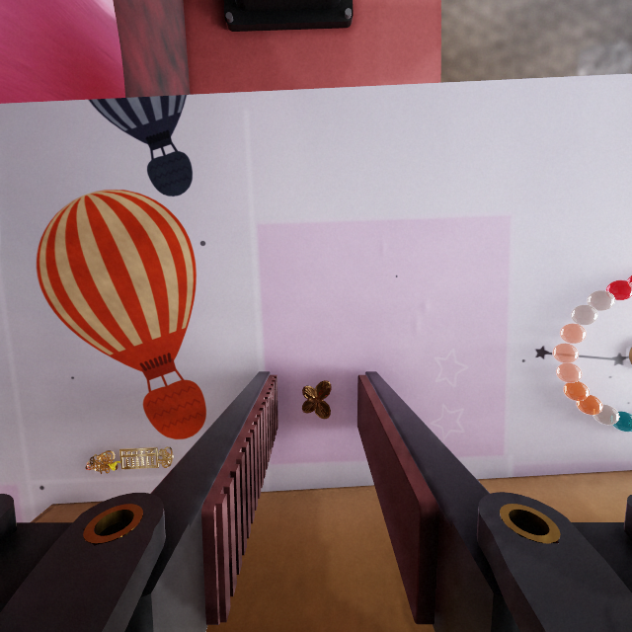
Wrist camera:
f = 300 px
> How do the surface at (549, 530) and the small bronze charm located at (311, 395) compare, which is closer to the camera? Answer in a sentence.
Measured from the camera, the closer of the surface at (549, 530) and the small bronze charm located at (311, 395) is the surface at (549, 530).
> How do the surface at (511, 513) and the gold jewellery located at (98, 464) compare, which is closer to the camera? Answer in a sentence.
Measured from the camera, the closer of the surface at (511, 513) and the gold jewellery located at (98, 464) is the surface at (511, 513).
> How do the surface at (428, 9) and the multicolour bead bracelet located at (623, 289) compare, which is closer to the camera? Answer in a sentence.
Measured from the camera, the closer of the surface at (428, 9) and the multicolour bead bracelet located at (623, 289) is the multicolour bead bracelet located at (623, 289).
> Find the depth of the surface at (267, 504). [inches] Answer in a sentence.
The camera is separated from the surface at (267, 504) by 4.5 inches.
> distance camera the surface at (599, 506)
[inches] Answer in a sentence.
Seen from the camera, the surface at (599, 506) lies at a depth of 4.1 inches.
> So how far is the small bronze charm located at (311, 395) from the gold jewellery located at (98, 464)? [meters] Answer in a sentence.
The segment joining the small bronze charm located at (311, 395) and the gold jewellery located at (98, 464) has a length of 0.088 meters.
